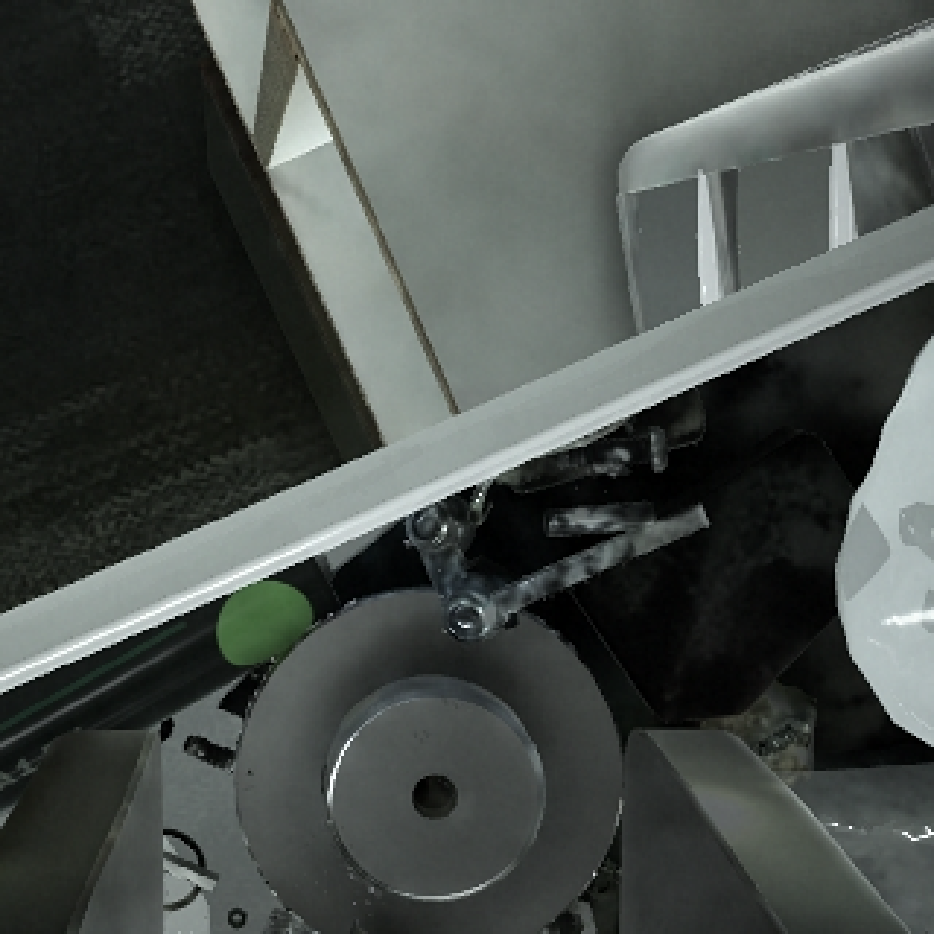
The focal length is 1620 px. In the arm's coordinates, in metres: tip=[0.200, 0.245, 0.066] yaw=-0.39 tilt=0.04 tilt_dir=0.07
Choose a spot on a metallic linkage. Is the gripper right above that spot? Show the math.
Metallic linkage: at (439, 538)
Spot straight below the gripper: (332, 642)
Gap right in the image ≈ 0.012 m
Gap up in the image ≈ 0.011 m
Image right, in the arm's axes = (cos(yaw), sin(yaw)) = (cos(-0.39), sin(-0.39)) = (0.925, -0.380)
Image up, in the arm's axes = (-sin(yaw), cos(yaw)) = (0.380, 0.925)
Move = gap right × image right + gap up × image up = 0.012 × (0.925, -0.380) + 0.011 × (0.380, 0.925) = (0.015, 0.006) m
Goal = tip + move = (0.200, 0.245) + (0.015, 0.006) = (0.215, 0.251) m
Length of the move = √(0.015² + 0.006²) = 0.016 m
Lined up (within 0.02 m)? 0.016 < 0.02, so yes
